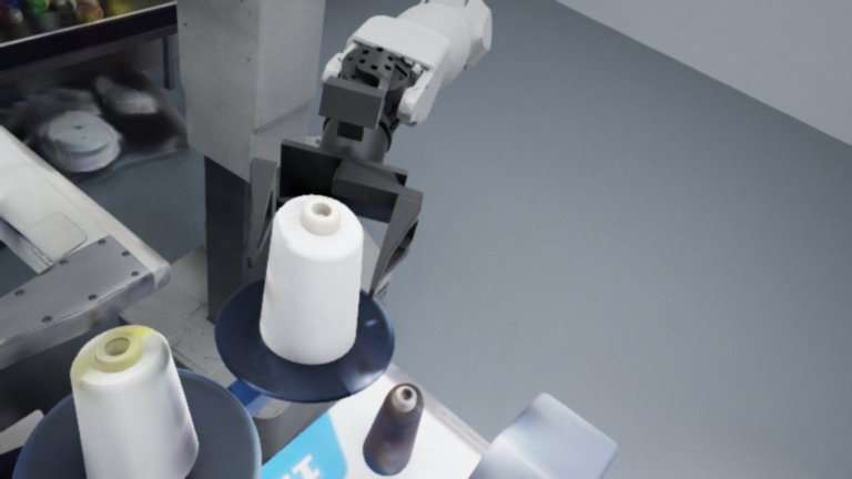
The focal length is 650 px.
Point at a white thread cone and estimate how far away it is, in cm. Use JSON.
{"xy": [132, 378], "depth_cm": 33.1}
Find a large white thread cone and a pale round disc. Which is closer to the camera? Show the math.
Large white thread cone: pixel (304, 272), depth: about 43.3 cm
Pale round disc: pixel (97, 150), depth: about 210.5 cm
Depths: 43.3 < 210.5
Answer: large white thread cone
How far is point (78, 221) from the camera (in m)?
0.885
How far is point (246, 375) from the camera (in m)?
0.470
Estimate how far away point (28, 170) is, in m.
0.933
